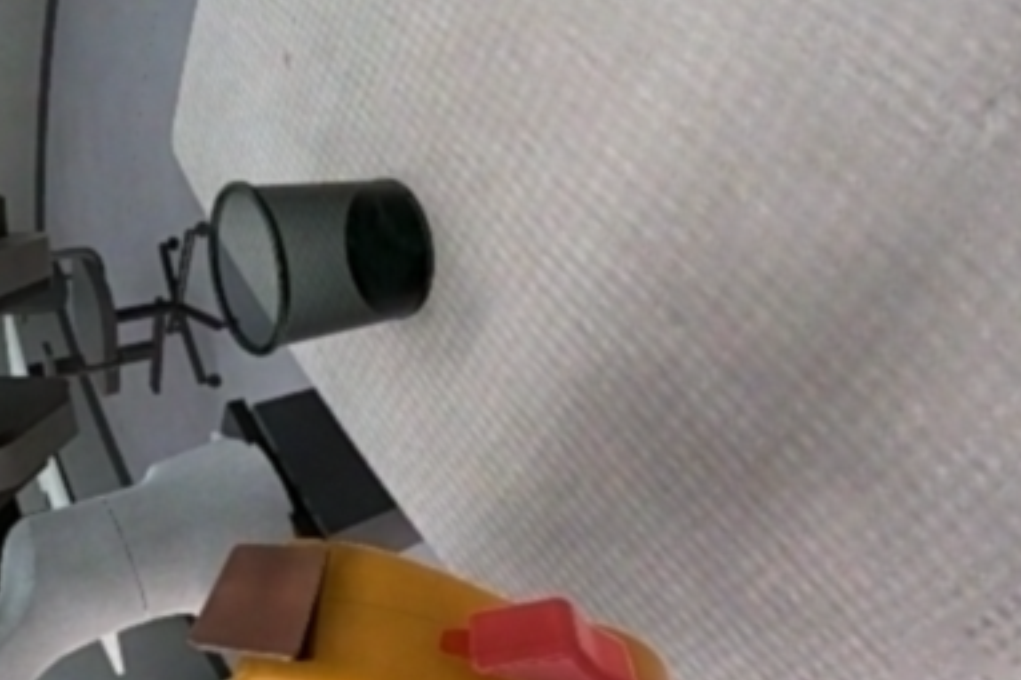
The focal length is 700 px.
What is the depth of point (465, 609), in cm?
8.8
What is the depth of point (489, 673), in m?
0.08
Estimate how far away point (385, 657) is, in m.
0.07
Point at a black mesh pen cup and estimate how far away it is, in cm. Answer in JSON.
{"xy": [289, 265], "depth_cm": 30.4}
